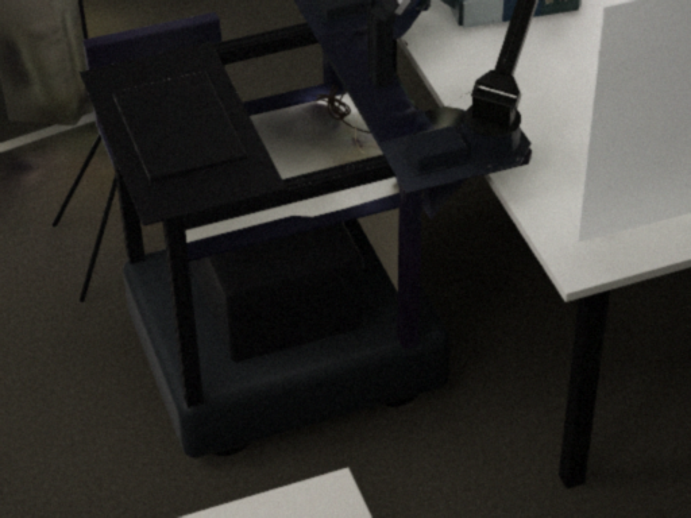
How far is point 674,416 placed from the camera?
435.0 cm

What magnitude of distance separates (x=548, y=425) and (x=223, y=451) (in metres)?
0.81

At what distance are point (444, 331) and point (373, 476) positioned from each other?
0.40m

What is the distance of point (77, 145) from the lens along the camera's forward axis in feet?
16.85

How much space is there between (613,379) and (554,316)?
26.3cm

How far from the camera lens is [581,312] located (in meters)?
3.80

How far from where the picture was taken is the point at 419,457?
4.26m

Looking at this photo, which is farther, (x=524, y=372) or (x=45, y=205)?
(x=45, y=205)

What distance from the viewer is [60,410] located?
14.400ft

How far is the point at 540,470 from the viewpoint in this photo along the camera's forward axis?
13.883 feet

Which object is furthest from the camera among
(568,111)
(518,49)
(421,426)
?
(421,426)

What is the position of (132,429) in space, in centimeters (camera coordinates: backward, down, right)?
(-434.1, 42.8, -53.3)

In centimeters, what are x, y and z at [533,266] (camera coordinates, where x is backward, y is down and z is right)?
(-474.1, 2.0, 51.6)

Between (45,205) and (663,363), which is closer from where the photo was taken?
(663,363)

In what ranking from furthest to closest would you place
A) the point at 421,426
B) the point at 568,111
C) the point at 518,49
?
the point at 421,426, the point at 568,111, the point at 518,49

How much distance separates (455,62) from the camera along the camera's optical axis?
419.5 centimetres

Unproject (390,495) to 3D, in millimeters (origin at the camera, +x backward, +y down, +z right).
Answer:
(-4181, 572, 109)

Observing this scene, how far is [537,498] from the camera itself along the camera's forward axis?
4.17 meters

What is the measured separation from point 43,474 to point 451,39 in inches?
57.58

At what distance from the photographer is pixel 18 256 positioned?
479.5 cm

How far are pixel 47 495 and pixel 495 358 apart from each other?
119.6cm

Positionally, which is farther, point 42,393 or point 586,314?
point 42,393

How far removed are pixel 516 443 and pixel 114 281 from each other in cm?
120.5
